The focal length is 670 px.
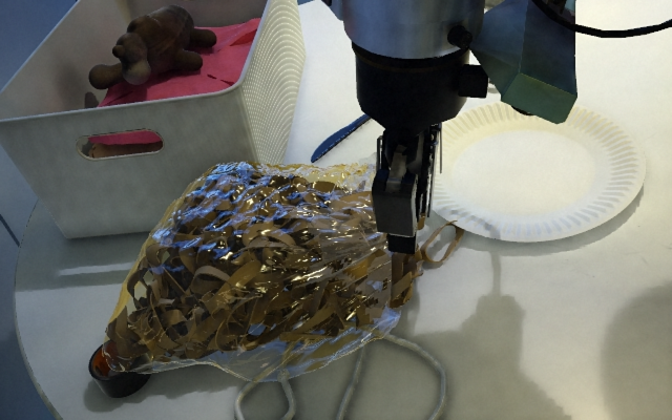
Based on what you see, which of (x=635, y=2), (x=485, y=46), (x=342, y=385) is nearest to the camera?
(x=485, y=46)

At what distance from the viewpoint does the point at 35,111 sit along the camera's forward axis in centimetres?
72.1

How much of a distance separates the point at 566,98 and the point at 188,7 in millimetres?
695

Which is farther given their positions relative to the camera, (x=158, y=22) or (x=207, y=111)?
(x=158, y=22)

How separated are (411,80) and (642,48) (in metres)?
0.530

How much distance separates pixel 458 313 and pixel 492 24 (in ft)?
0.807

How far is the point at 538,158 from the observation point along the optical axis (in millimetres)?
690

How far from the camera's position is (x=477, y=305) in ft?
1.841

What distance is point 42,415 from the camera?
1169 millimetres

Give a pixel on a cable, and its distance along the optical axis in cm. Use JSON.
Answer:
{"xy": [438, 365], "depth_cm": 51.6}

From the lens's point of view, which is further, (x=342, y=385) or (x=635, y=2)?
(x=635, y=2)

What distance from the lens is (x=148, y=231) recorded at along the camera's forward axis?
72.0cm

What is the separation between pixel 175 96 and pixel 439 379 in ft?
1.471

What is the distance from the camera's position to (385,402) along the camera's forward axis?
50.6 centimetres

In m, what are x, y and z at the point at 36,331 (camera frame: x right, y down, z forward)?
(-0.285, 0.115, 0.636)

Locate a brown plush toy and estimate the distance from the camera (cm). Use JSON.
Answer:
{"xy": [146, 42], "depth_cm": 75.9}

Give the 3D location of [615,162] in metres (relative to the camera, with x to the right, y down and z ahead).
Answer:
(0.272, -0.046, 0.651)

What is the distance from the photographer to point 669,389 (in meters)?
0.472

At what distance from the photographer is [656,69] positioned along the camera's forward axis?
774 millimetres
